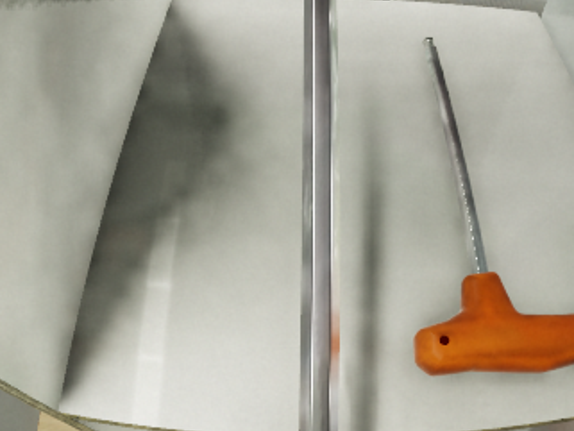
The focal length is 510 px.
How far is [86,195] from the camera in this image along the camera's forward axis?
0.23 m

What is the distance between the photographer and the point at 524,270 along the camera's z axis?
231 mm

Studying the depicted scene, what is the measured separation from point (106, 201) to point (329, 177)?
15.4 cm

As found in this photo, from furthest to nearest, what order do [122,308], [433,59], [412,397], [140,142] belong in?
[433,59]
[140,142]
[122,308]
[412,397]

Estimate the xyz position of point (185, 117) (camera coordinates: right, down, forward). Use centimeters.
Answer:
(-5.8, -5.5, 28.5)

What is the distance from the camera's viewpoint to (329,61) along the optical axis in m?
0.15

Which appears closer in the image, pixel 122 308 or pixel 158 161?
pixel 122 308

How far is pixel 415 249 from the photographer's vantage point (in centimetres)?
23.9

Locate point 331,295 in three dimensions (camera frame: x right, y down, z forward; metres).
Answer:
(0.012, 0.022, 0.136)

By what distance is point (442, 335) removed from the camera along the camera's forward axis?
0.640 ft

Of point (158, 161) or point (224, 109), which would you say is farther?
point (224, 109)

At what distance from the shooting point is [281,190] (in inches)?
10.15

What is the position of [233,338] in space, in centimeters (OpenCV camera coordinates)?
(-2.3, 5.3, 21.6)

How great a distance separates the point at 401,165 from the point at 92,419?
195 mm

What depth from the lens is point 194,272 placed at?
9.17 inches

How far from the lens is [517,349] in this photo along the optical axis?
19.0 centimetres

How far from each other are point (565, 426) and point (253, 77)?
316mm

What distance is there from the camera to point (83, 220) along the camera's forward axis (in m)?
0.23

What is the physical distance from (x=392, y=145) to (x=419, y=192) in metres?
0.03

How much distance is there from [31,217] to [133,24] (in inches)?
5.85

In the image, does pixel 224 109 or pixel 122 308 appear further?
pixel 224 109

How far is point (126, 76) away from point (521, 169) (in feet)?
0.74

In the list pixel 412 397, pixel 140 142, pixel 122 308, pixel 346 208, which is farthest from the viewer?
pixel 140 142
